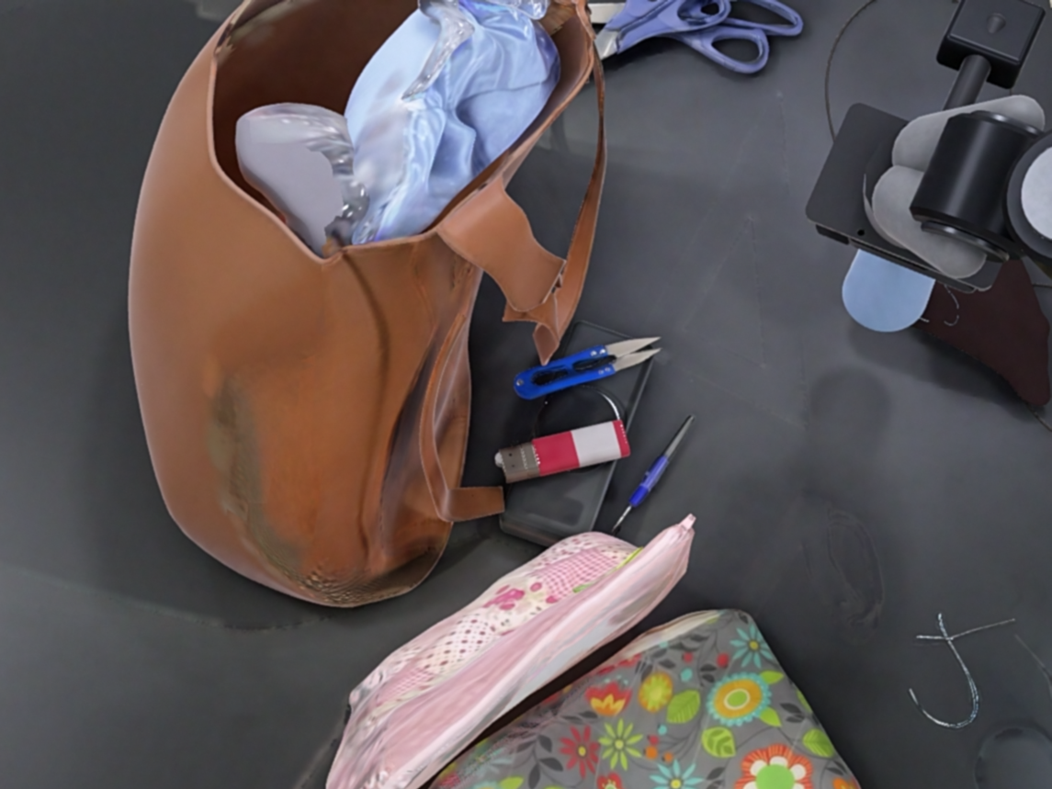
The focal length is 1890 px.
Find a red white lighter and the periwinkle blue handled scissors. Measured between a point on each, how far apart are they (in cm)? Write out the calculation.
Red white lighter: at (536, 461), depth ≈ 116.3 cm
Periwinkle blue handled scissors: at (702, 40), depth ≈ 129.0 cm
Offset across the image ≈ 30.9 cm
Depth offset = 129.0 − 116.3 = 12.7 cm
Distance = √(offset across the image² + depth offset²) = √(30.9² + 12.7²) = 33.4 cm
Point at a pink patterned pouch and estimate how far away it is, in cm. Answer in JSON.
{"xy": [465, 674], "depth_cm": 103.1}
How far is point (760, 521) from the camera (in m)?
1.185
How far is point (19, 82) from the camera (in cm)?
131.8
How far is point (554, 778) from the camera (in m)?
1.073
